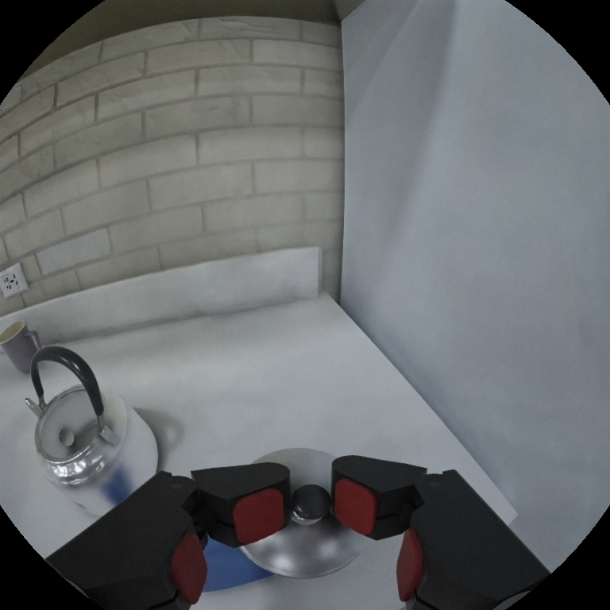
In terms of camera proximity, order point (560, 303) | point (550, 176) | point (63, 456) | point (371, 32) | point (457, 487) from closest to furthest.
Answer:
point (457, 487) → point (550, 176) → point (560, 303) → point (63, 456) → point (371, 32)

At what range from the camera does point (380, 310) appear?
459 millimetres

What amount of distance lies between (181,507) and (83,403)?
0.309 meters

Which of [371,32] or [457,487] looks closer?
[457,487]

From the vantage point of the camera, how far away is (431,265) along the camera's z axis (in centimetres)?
30.7

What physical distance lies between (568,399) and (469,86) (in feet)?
1.084

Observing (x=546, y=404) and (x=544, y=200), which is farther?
(x=546, y=404)

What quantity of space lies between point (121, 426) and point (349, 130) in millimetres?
585

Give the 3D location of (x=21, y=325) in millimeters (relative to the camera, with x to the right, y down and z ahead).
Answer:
(-664, 47, 312)

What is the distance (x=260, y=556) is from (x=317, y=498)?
60 mm

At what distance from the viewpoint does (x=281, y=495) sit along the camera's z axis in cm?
10.7

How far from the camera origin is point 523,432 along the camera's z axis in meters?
0.179

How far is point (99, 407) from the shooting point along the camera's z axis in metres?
0.160

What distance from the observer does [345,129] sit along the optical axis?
416 mm

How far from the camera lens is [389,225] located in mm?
378

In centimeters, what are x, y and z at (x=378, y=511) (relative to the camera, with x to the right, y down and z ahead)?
(3.7, 10.5, 9.4)

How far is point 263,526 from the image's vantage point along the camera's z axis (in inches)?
3.76
